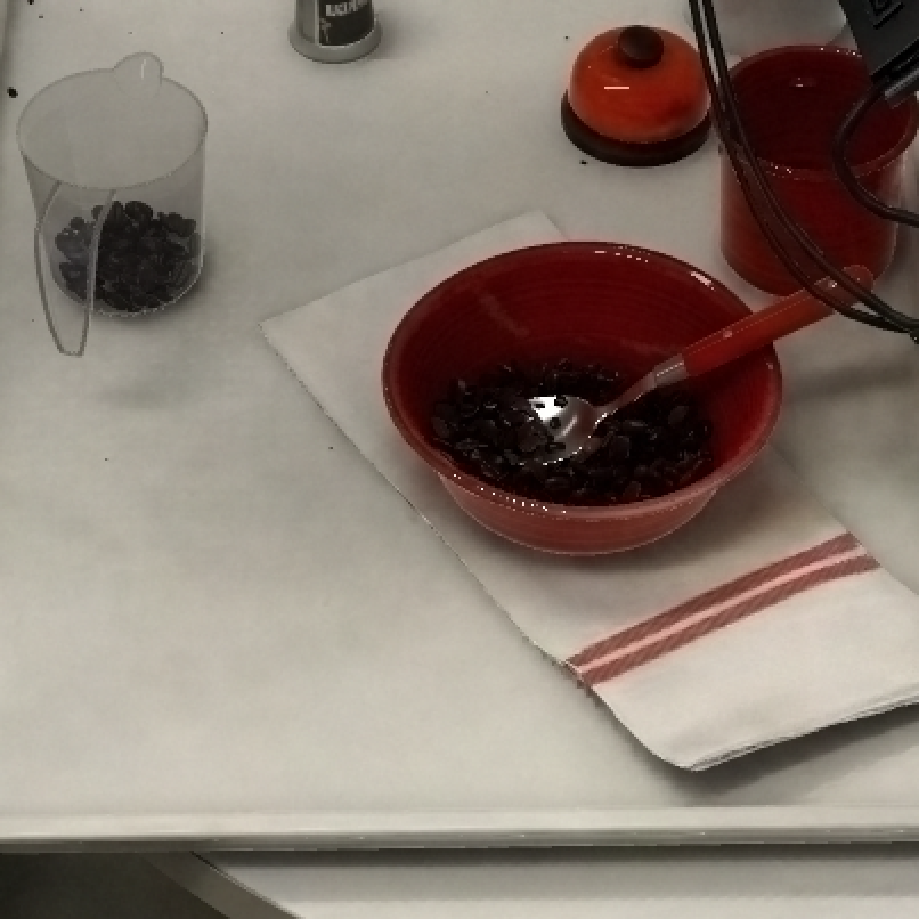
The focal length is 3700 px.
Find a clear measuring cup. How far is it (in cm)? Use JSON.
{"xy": [128, 258], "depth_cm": 159.2}
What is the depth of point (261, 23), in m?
1.765
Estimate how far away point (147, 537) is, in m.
1.539
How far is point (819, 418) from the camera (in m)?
1.602
